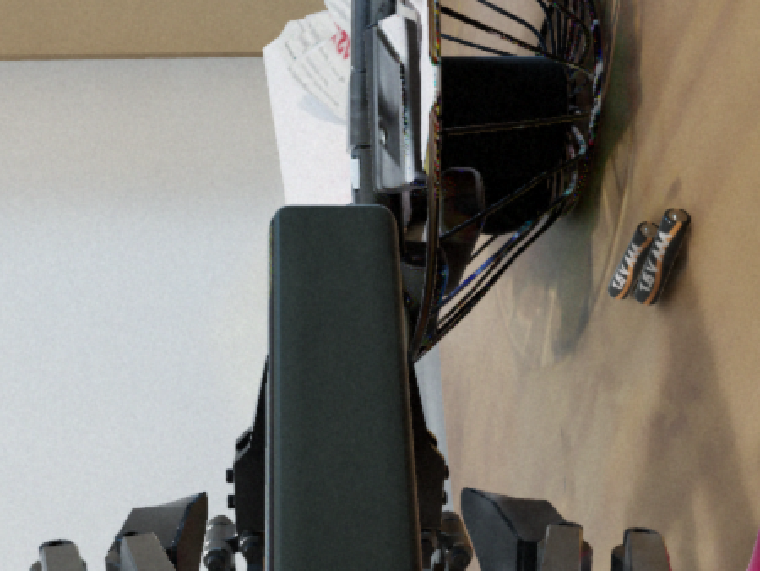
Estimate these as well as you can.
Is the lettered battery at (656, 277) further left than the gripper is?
no
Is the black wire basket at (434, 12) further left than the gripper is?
no
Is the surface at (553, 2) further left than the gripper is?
no
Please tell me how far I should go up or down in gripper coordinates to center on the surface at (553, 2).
6.7 inches up
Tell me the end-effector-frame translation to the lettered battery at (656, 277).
5.4 inches to the right, 1.9 inches up, 5.7 inches forward
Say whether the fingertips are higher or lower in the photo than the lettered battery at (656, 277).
lower
